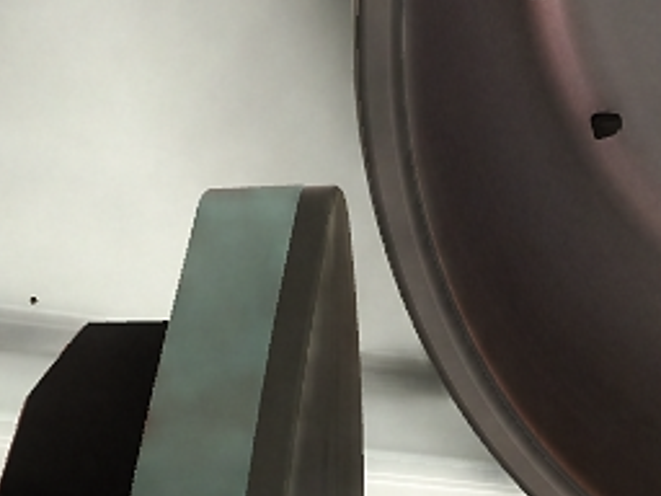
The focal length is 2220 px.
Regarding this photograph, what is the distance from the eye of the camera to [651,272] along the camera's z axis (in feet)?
1.304

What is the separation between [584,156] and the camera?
38.2cm

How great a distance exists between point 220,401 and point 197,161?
0.288 meters

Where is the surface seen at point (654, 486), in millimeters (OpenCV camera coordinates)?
(56, 42, 384)

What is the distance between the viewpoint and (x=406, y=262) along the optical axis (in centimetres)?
32.5

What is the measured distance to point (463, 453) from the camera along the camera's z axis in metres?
0.400

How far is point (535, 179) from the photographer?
376mm

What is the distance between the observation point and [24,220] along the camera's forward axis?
38.1 centimetres

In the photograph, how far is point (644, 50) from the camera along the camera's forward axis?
0.375 metres

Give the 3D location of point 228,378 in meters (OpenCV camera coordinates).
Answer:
(-0.004, 0.005, 0.094)

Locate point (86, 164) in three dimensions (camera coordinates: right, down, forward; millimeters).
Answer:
(-40, -14, 377)

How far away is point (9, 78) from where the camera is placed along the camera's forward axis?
0.365 m

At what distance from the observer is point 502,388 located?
1.135 ft
